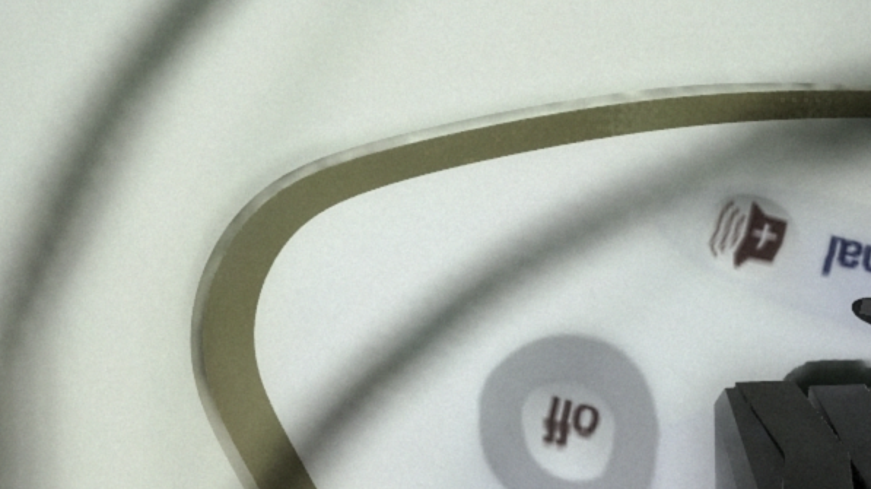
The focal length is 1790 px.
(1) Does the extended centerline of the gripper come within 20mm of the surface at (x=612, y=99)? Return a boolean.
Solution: False
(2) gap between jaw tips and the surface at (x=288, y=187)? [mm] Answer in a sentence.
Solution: I'd put it at 61mm.
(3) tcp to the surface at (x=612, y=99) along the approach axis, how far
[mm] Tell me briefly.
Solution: 32mm more.
